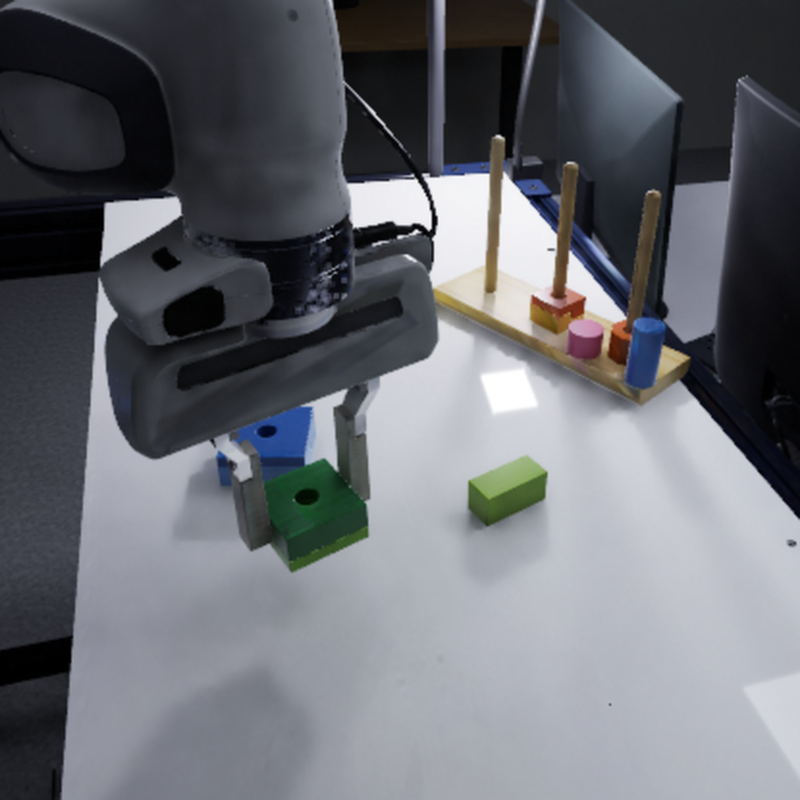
The light green block at pixel (519, 486) — how wide is it in reality?
Answer:
~39 mm
Does a 120 mm opening suffice to grasp the dark green square block at pixel (317, 519) across its width? Return a boolean.
Answer:
true
From the camera's point of view, is the wooden stand at pixel (473, 301) or the blue cylinder block at pixel (654, 328) farther away?
Answer:
the wooden stand
Which of the dark green square block at pixel (317, 519) and the light green block at pixel (519, 486) is the camera farther from?
Answer:
the light green block
Please determine how far apart the blue cylinder block at pixel (654, 328) and the light green block at pixel (519, 486) are.
Answer:
~210 mm
What is the length of the light green block at pixel (519, 486) at its widest or tallest, whichever is longer?
Answer:
~70 mm
